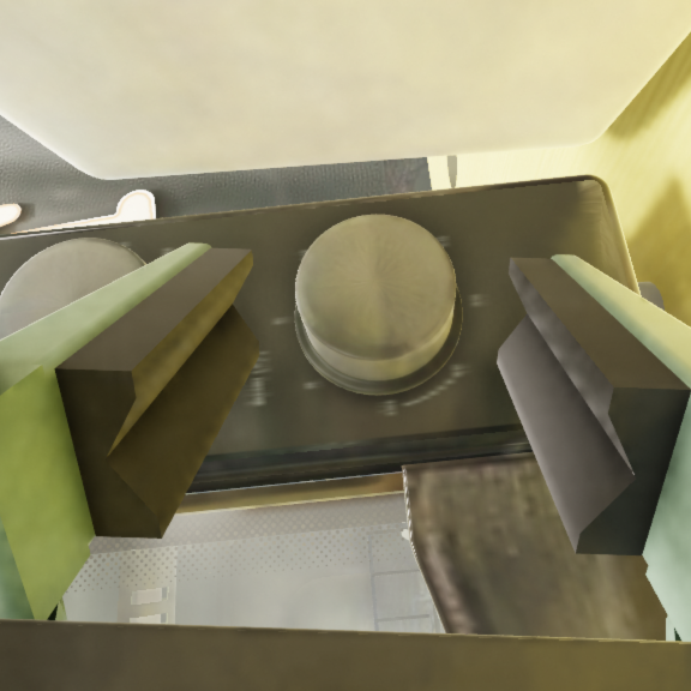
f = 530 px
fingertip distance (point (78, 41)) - 2.8 inches
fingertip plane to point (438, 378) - 0.4 inches
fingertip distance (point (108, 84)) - 2.8 inches
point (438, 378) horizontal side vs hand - right
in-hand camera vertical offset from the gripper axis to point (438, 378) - 0.8 inches down
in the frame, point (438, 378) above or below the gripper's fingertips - below
